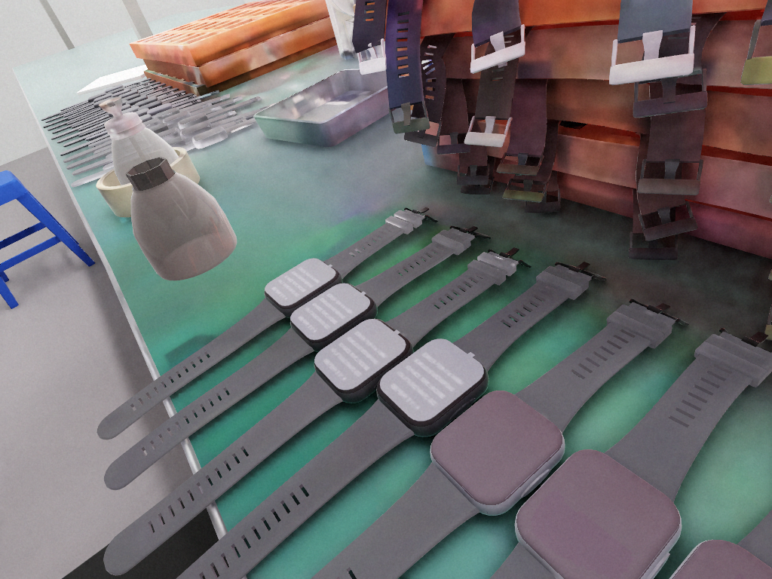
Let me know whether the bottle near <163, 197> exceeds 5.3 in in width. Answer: No.
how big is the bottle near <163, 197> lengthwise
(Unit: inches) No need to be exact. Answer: Roughly 4 in.
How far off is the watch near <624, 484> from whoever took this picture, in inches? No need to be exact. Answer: Roughly 6 in.
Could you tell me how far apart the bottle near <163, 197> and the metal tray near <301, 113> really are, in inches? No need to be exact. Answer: Roughly 13 in.
